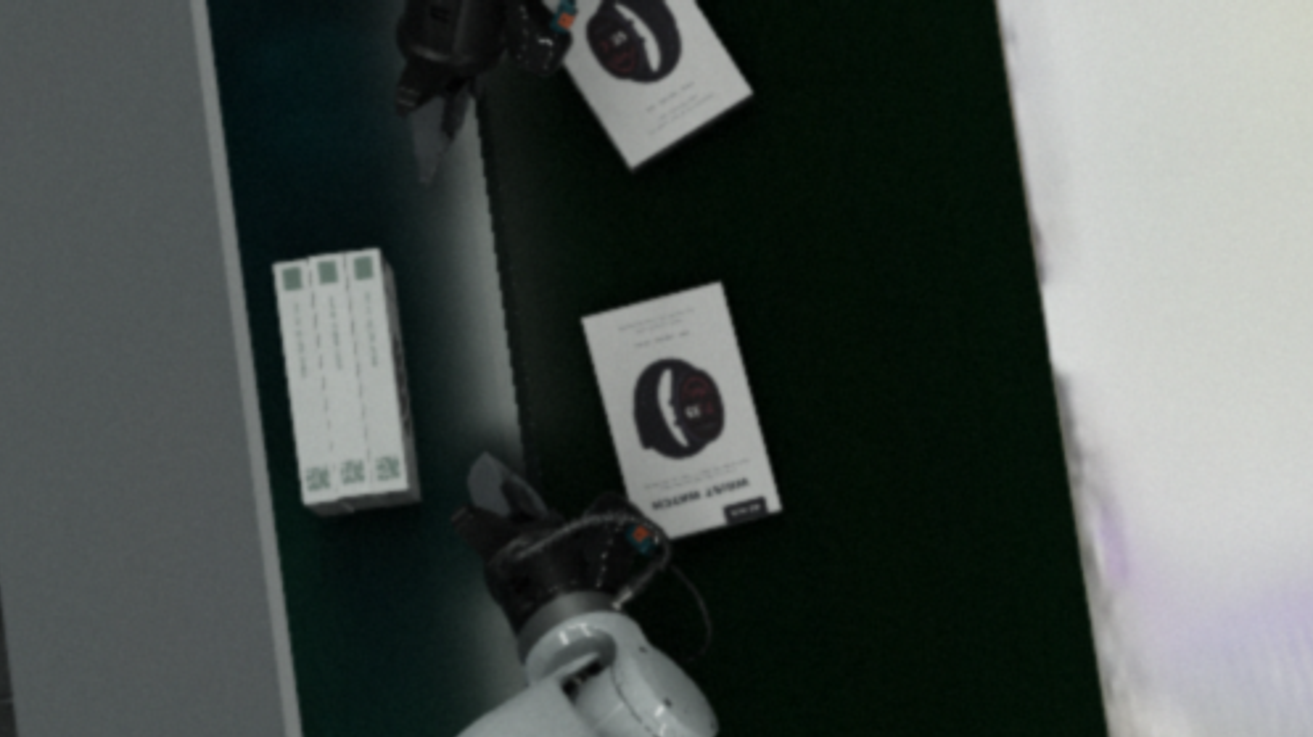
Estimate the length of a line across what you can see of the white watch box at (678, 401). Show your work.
Physical size ~ 16.5 cm
Edge pixels: (651, 298), (712, 530)
Size in pixels = sqrt((712 - 651)**2 + (530 - 298)**2) = 240 px
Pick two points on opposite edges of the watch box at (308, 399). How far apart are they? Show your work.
Physical size ~ 17.1 cm
Edge pixels: (284, 261), (329, 514)
Size in pixels = sqrt((329 - 284)**2 + (514 - 261)**2) = 257 px
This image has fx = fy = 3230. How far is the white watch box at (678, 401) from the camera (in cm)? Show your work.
Depth = focal length * physical size / size in pixels = 3230 * 16.5 / 240 = 222.1 cm
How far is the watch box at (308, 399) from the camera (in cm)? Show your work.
Depth = focal length * physical size / size in pixels = 3230 * 17.1 / 257 = 214.9 cm
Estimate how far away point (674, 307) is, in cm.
221.0
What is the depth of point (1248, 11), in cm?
175.7
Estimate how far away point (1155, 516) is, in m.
1.734
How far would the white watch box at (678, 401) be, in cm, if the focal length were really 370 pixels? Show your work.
Depth = focal length * physical size / size in pixels = 370 * 16.5 / 240 = 25.4 cm
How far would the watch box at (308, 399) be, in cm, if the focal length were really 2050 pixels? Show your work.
Depth = focal length * physical size / size in pixels = 2050 * 17.1 / 257 = 136.4 cm
